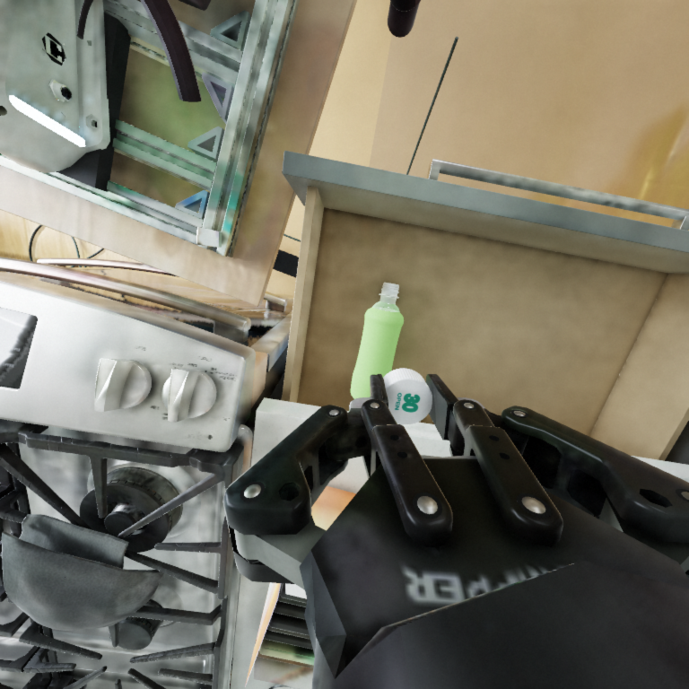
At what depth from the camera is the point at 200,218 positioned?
1.247 feet

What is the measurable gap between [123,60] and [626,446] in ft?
3.11

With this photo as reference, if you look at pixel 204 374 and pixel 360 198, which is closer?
pixel 204 374

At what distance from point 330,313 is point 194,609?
561mm

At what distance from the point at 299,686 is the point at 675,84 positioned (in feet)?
6.29

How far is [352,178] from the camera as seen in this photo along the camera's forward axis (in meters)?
0.30

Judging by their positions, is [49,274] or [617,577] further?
[49,274]

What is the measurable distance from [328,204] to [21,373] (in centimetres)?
42.8

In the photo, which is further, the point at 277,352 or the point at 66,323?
the point at 277,352

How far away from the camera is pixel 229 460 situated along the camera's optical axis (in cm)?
29.8

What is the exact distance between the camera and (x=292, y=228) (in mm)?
1100

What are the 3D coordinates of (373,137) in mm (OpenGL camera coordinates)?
(110, 782, -1013)

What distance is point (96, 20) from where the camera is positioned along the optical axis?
0.30 metres

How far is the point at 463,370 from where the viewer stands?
507 millimetres

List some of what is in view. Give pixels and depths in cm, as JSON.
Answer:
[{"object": "green bottle", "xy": [369, 359], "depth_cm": 43.8}, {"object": "grey cloth", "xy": [91, 582], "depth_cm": 30.9}, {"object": "range knob", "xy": [129, 383], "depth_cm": 28.3}]

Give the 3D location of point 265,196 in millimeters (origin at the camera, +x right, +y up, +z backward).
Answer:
(-120, 222, -404)

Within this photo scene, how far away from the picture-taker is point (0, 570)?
403mm

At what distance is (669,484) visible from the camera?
0.08 meters
